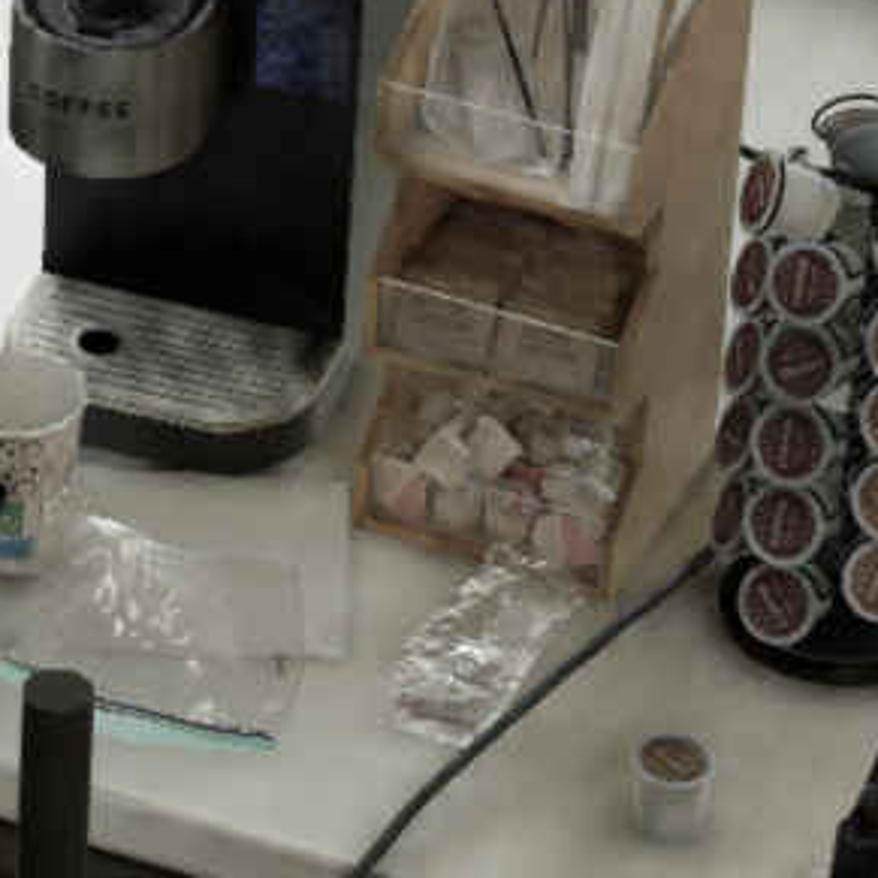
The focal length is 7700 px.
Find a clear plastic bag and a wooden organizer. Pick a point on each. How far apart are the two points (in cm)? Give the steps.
Clear plastic bag: pixel (230, 632), depth ≈ 451.1 cm
Wooden organizer: pixel (683, 339), depth ≈ 463.1 cm
Offset in the image plane ≈ 32.3 cm
Depth offset = 463.1 − 451.1 = 12.0 cm
Straight-line distance = √(offset in the image plane² + depth offset²) = √(32.3² + 12.0²) = 34.5 cm
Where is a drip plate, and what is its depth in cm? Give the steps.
Position in the image: (197, 387)
Edges: (6, 324), (316, 395)
Size in the image = √((316 − 6)² + (395 − 324)²) = 318 px
Real size ≈ 20.2 cm
Depth = focal length × real size ÷ size in the image = 7700 × 20.2 ÷ 318 = 489.1 cm
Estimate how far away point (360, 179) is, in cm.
473.1
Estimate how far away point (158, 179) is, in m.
4.762
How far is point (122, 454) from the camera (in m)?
4.734
